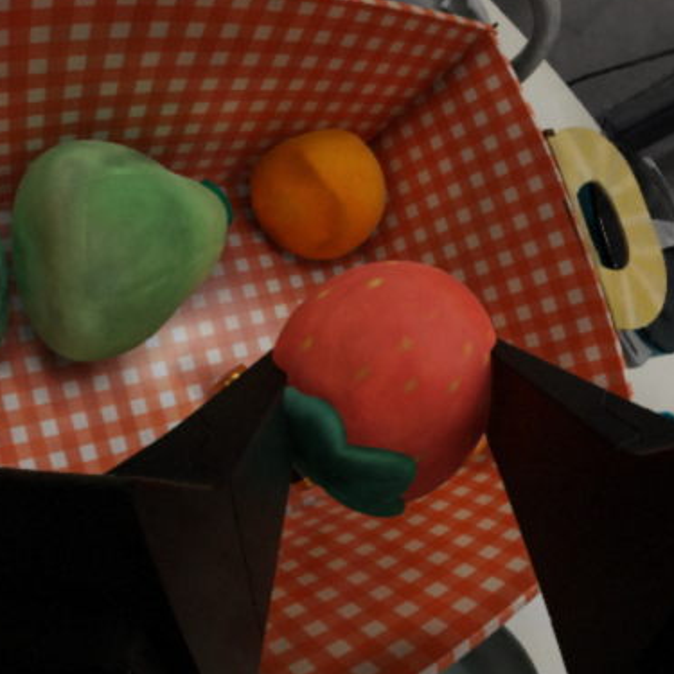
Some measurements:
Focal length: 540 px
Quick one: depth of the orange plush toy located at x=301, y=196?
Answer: It's about 19.2 centimeters away.
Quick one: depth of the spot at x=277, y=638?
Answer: It's about 12.0 centimeters away.
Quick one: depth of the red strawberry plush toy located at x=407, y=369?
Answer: It's about 8.7 centimeters away.
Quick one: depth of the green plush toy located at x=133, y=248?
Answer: It's about 12.8 centimeters away.
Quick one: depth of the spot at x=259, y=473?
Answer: It's about 7.4 centimeters away.
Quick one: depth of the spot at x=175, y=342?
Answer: It's about 18.3 centimeters away.
